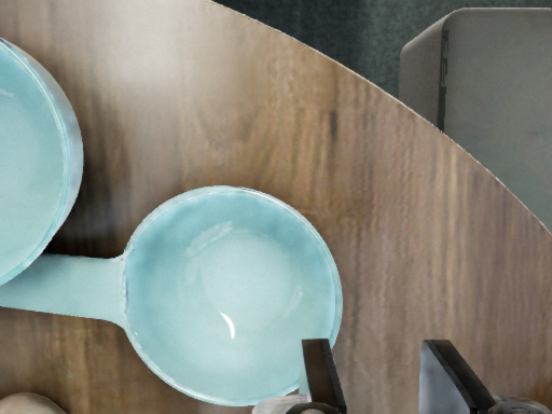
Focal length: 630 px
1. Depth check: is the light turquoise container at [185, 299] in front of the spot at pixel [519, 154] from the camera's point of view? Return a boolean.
true
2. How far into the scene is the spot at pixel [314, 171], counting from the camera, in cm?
It's 26 centimeters away.
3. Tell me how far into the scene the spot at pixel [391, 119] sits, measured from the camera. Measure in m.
The depth is 0.26 meters.
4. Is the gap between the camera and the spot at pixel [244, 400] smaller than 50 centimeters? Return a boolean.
true
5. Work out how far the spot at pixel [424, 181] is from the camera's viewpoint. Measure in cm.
Depth: 26 centimeters.
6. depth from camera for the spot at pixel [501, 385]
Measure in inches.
11 inches from the camera.
